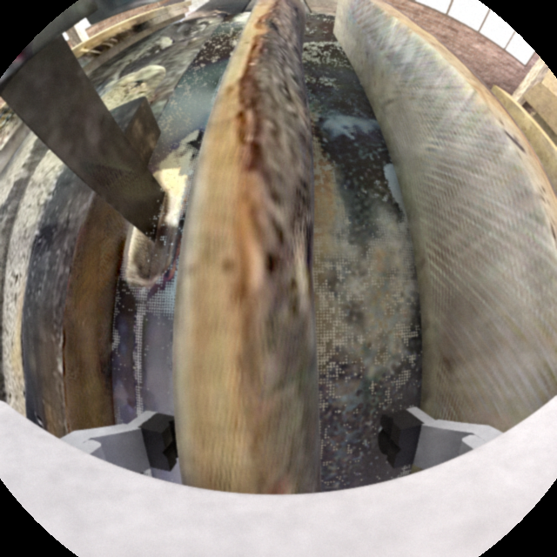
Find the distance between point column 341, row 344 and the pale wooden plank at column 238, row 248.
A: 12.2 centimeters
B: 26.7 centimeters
A

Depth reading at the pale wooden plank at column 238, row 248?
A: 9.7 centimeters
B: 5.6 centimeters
B

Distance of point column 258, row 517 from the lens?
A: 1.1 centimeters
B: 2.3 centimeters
B

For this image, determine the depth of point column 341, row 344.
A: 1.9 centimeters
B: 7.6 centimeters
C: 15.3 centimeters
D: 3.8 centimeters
C

